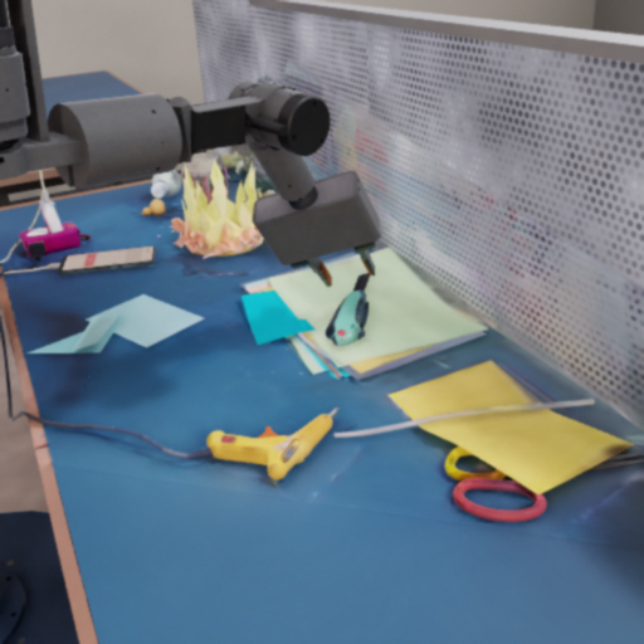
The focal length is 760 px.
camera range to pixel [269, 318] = 108.4 cm
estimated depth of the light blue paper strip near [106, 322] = 109.5 cm
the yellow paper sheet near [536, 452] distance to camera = 76.4 cm
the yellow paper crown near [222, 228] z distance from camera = 129.4 cm
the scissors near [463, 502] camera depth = 71.1 cm
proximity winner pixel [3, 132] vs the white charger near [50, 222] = pixel [3, 132]
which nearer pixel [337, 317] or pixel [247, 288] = pixel [337, 317]
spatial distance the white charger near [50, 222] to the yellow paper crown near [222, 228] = 32.9 cm
